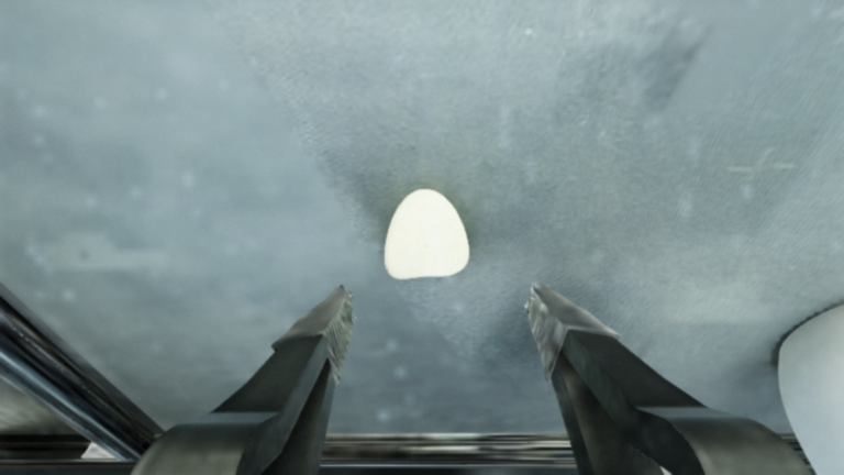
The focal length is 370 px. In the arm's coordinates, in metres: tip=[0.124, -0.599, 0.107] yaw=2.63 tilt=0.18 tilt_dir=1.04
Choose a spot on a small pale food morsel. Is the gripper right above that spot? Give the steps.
Small pale food morsel: at (421, 245)
Spot straight below the gripper: (437, 242)
Error right in the picture ≈ -0.007 m
Error up in the picture ≈ -0.003 m
Picture right, in the arm's axes = (cos(yaw), sin(yaw)) = (cos(2.63), sin(2.63)) = (-0.872, 0.490)
Picture up, in the arm's axes = (-sin(yaw), cos(yaw)) = (-0.490, -0.872)
Move = error right × picture right + error up × picture up = -0.007 × (-0.872, 0.490) + (-0.003) × (-0.490, -0.872) = (0.008, -0.001) m
Target = tip + move = (0.124, -0.599) + (0.008, -0.001) = (0.132, -0.600) m
Length of the move = √(0.008² + (-0.001)²) = 0.008 m
Lined up (within 0.02 m)? 0.008 < 0.02, so yes
